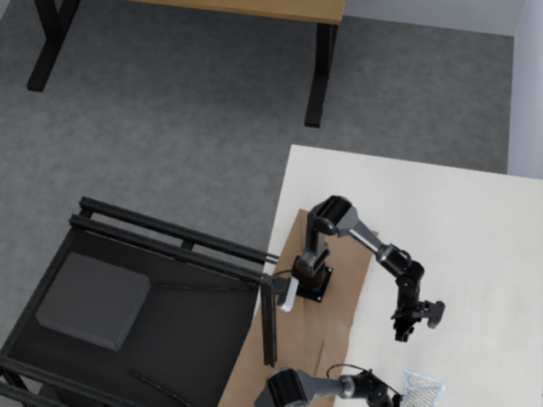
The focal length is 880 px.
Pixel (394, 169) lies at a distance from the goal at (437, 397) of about 0.86m.
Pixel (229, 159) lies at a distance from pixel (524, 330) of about 1.68m.
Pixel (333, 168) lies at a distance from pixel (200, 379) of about 0.83m.
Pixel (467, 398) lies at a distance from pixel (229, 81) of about 2.13m.
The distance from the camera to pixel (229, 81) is 4.12m.
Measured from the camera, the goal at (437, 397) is 2.32m away.
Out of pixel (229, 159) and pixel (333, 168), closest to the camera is pixel (333, 168).
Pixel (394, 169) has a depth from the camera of 2.91m.
